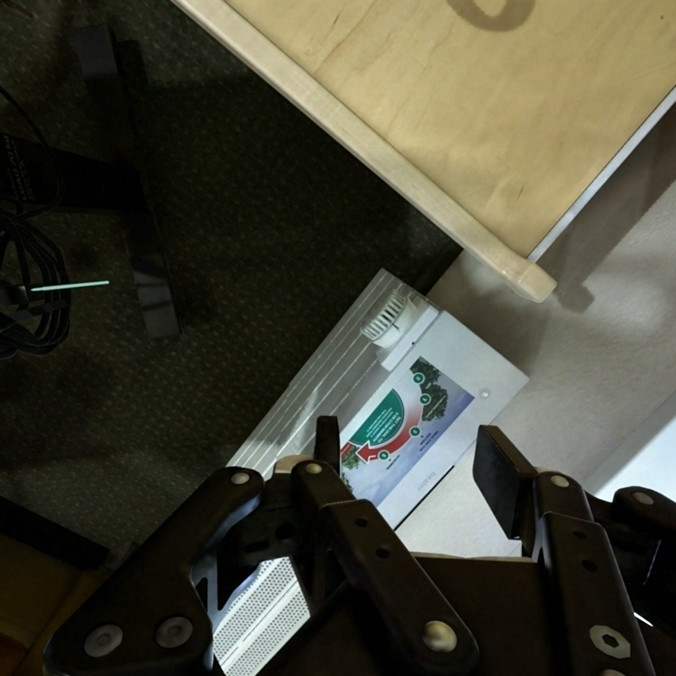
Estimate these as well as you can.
the surface at (296, 291) distance from lens ... 1.03 m
the surface at (209, 304) distance from lens ... 1.03 m
the surface at (218, 360) distance from lens ... 1.06 m
